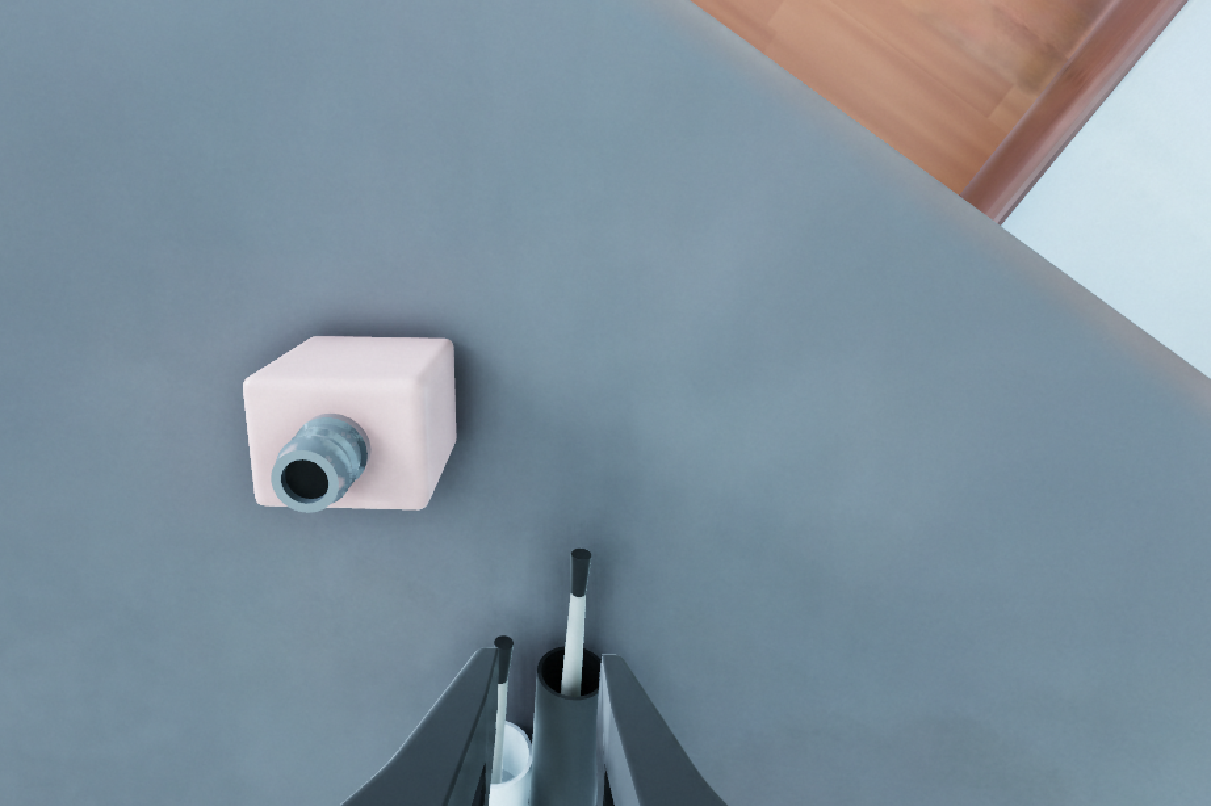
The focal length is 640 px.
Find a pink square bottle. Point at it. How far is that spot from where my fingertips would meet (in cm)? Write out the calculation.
Where the fingertips would meet: pixel (548, 685), depth ≈ 9.9 cm
Pink square bottle: pixel (343, 441), depth ≈ 10.5 cm
Forward = object depth - fingertip depth = 10.5 - 9.9 = 0.6 cm
Right of the fingertips ≈ -3.4 cm
Down from the fingertips ≈ -3.7 cm
Total distance = √(forward² + right² + down²) = √(0.6² + (-3.4)² + (-3.7)²) = 5.1 cm
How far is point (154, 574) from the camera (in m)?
0.156
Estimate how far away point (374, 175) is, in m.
0.132
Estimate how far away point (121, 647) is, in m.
0.161
